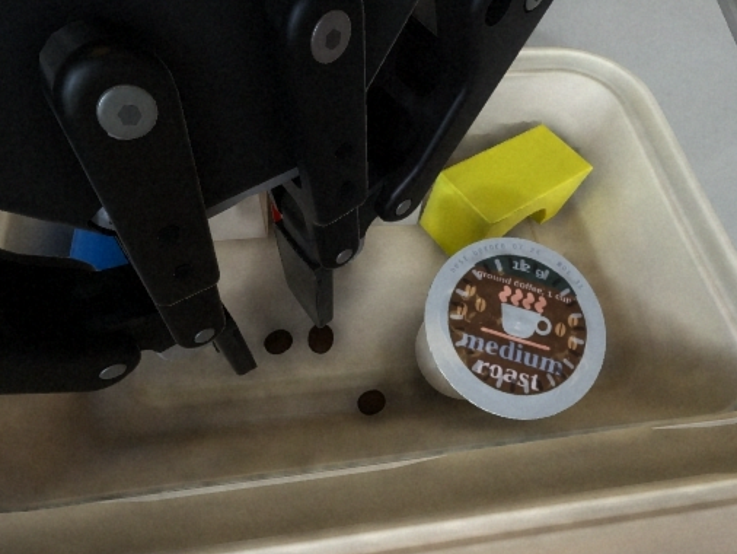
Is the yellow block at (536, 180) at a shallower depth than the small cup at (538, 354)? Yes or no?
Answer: No.
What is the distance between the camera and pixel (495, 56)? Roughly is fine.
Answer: 8 cm.
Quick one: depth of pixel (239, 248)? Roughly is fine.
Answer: 17 cm.
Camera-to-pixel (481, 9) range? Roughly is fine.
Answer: 7 cm.
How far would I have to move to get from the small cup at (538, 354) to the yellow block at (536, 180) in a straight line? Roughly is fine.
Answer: 8 cm.
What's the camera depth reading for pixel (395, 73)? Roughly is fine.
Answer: 10 cm.
